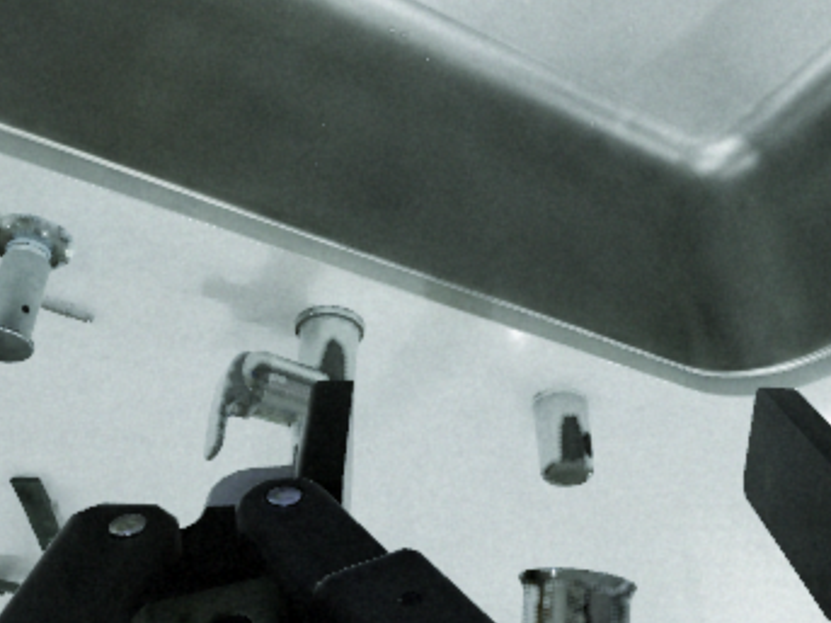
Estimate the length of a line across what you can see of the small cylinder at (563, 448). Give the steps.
Real size ≈ 7.2 cm
Edges: (559, 393), (567, 486)
Size in pixels = √((567 − 559)² + (486 − 393)²) = 93 px
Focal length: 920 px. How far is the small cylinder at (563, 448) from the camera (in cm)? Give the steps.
Distance from the camera = focal length × real size / size in pixels = 920 × 7.2 / 93 = 71.2 cm
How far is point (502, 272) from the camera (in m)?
0.686
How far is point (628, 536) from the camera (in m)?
0.960
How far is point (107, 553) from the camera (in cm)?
10.3
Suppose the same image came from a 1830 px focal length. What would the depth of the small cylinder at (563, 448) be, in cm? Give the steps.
Distance from the camera = focal length × real size / size in pixels = 1830 × 7.2 / 93 = 141.7 cm
